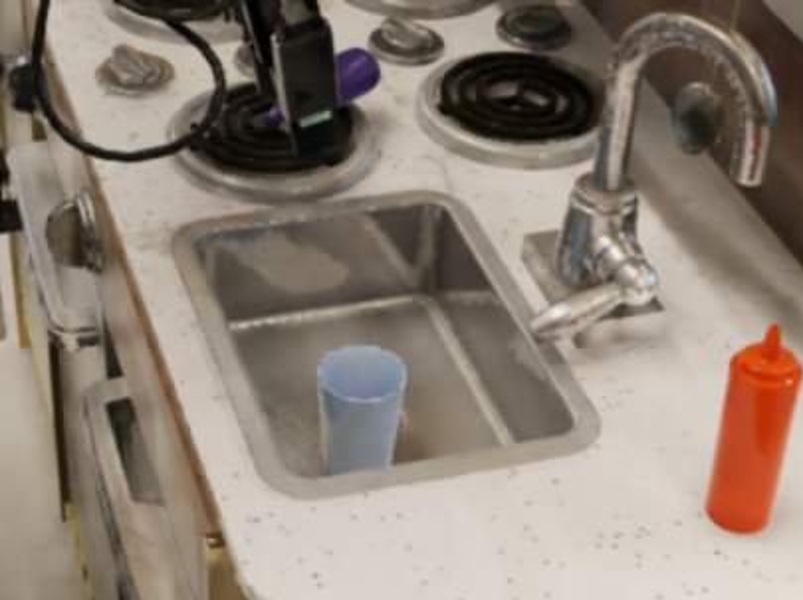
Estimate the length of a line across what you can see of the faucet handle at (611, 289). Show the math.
Physical size ≈ 6.5 cm
Edge pixels: (557, 340), (645, 259)
Size in the image = √((645 − 557)² + (340 − 259)²) = 120 px
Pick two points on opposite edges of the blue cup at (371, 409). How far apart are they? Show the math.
Physical size ≈ 4.4 cm
Edge pixels: (319, 409), (400, 409)
Size in the image = 400 − 319 = 81 px
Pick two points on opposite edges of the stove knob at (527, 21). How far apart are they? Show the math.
Physical size ≈ 4.1 cm
Edge pixels: (506, 21), (562, 21)
Size in the image = 562 − 506 = 56 px
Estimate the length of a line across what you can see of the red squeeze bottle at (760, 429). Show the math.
Physical size ≈ 3.4 cm
Edge pixels: (720, 421), (790, 436)
Size in the image = √((790 − 720)² + (436 − 421)²) = 72 px
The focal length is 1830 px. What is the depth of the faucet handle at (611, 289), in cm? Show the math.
Depth = focal length × physical size ÷ size in the image = 1830 × 6.5 ÷ 120 = 99.1 cm
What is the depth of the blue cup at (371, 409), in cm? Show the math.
Depth = focal length × physical size ÷ size in the image = 1830 × 4.4 ÷ 81 = 99.4 cm
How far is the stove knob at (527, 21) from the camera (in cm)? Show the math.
Depth = focal length × physical size ÷ size in the image = 1830 × 4.1 ÷ 56 = 134.0 cm
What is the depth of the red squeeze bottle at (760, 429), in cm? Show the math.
Depth = focal length × physical size ÷ size in the image = 1830 × 3.4 ÷ 72 = 86.4 cm
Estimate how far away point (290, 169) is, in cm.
111.8
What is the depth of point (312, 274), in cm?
112.4
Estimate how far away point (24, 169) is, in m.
1.366
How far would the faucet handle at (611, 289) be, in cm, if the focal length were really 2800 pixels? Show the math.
Depth = focal length × physical size ÷ size in the image = 2800 × 6.5 ÷ 120 = 151.7 cm
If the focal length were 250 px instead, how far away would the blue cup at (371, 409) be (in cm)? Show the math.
Depth = focal length × physical size ÷ size in the image = 250 × 4.4 ÷ 81 = 13.6 cm
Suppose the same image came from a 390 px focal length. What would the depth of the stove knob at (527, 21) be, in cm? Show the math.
Depth = focal length × physical size ÷ size in the image = 390 × 4.1 ÷ 56 = 28.6 cm
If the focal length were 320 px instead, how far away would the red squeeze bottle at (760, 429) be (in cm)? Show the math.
Depth = focal length × physical size ÷ size in the image = 320 × 3.4 ÷ 72 = 15.1 cm
